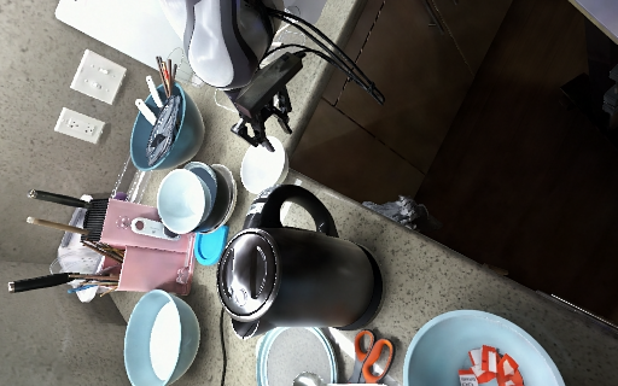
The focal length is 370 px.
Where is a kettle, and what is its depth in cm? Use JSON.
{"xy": [312, 279], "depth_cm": 49.7}
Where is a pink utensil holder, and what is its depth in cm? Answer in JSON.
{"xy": [149, 274], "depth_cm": 87.3}
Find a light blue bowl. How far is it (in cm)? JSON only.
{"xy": [438, 339], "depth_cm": 51.3}
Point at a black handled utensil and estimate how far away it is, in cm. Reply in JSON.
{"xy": [15, 288], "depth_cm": 76.4}
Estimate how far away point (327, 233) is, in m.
0.649
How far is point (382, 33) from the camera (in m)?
0.954
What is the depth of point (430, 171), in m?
1.533
